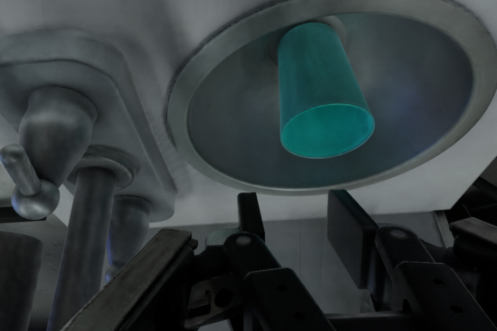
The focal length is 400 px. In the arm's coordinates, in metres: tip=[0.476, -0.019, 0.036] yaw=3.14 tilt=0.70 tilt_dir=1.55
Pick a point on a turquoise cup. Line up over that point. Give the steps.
Turquoise cup: at (341, 109)
Where the gripper would land: (266, 24)
Gap right in the image ≈ 0.044 m
Gap up in the image ≈ -0.031 m
Image right, in the arm's axes = (cos(yaw), sin(yaw)) = (cos(3.14), sin(3.14)) = (-1.000, 0.002)
Image up, in the arm's axes = (-sin(yaw), cos(yaw)) = (-0.002, -1.000)
Move = gap right × image right + gap up × image up = 0.044 × (-1.000, 0.002) + (-0.031) × (-0.002, -1.000) = (-0.044, 0.031) m
Goal = tip + move = (0.476, -0.019) + (-0.044, 0.031) = (0.432, 0.012) m
Length of the move = √((-0.044)² + 0.031²) = 0.054 m
Lined up before the move (within 0.02 m)? 0.054 ≥ 0.02, so no
